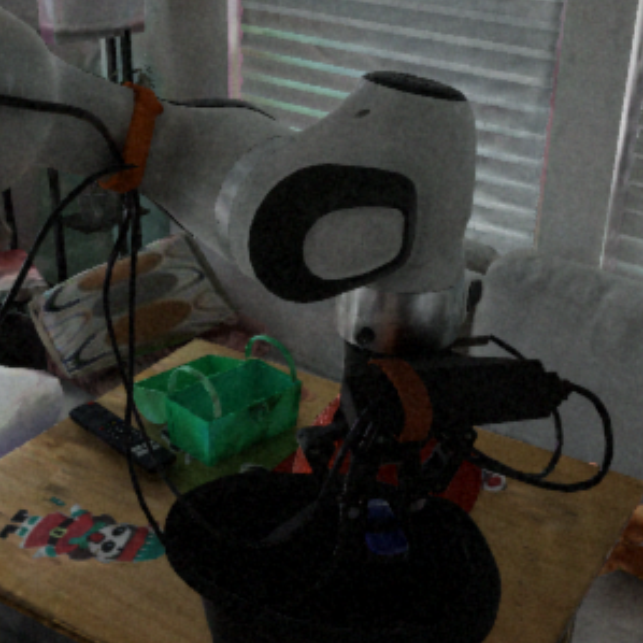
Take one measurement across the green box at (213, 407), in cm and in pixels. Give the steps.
Physical size ≈ 15.2 cm
Opposite edges: (168, 426), (296, 375)
Apparent size = √((296 − 168)² + (426 − 375)²) = 138 px
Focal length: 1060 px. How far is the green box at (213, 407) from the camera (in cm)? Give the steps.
Distance from the camera = focal length × physical size / apparent size = 1060 × 15.2 / 138 = 116.8 cm
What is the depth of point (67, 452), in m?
1.155
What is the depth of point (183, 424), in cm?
114.8
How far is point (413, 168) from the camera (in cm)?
65.2
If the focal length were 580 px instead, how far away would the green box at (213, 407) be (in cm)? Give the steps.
Distance from the camera = focal length × physical size / apparent size = 580 × 15.2 / 138 = 63.9 cm
